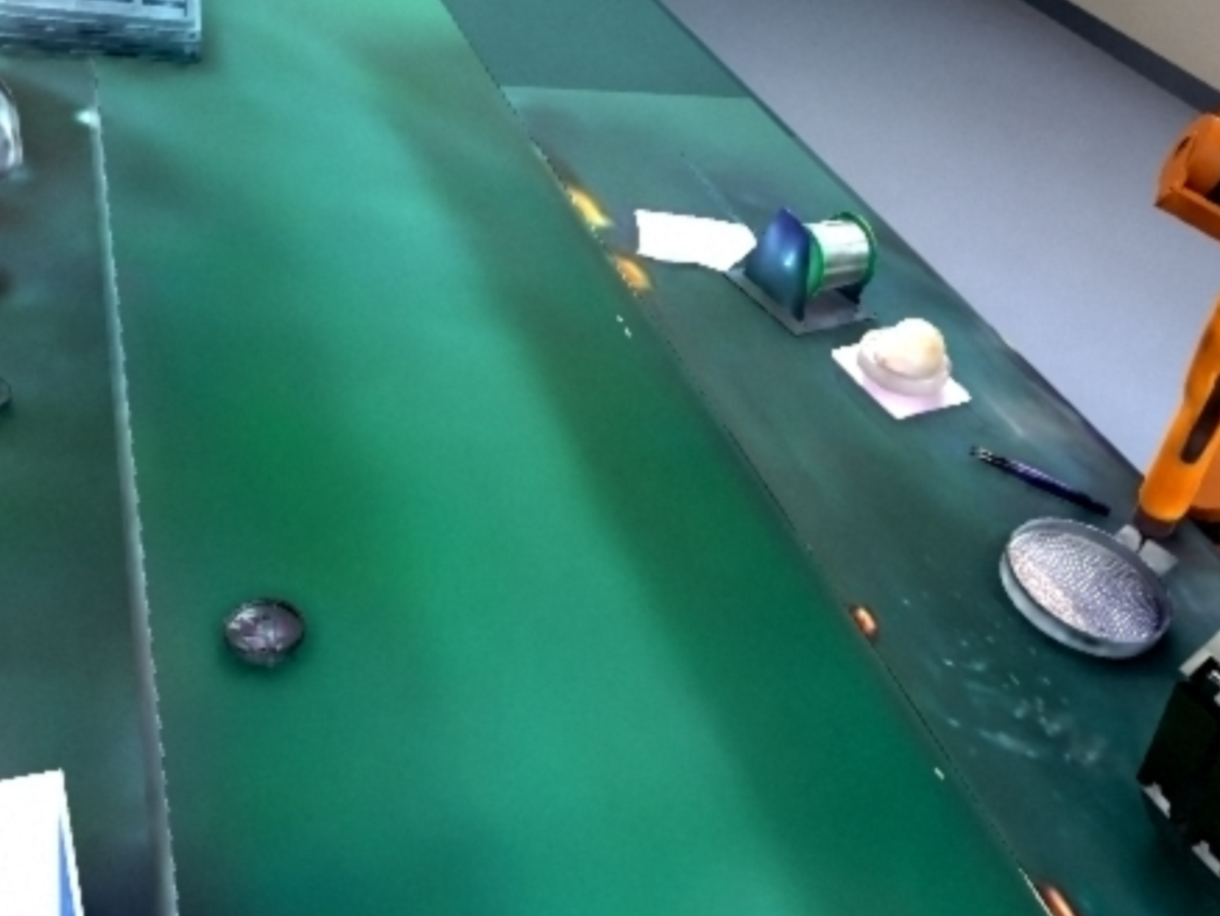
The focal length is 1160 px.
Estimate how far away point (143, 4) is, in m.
1.129
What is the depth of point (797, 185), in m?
1.221
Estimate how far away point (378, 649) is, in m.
0.615
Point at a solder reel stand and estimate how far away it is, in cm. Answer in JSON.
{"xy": [841, 252], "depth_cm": 98.0}
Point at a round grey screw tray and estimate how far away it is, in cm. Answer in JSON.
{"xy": [1120, 593], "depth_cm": 78.6}
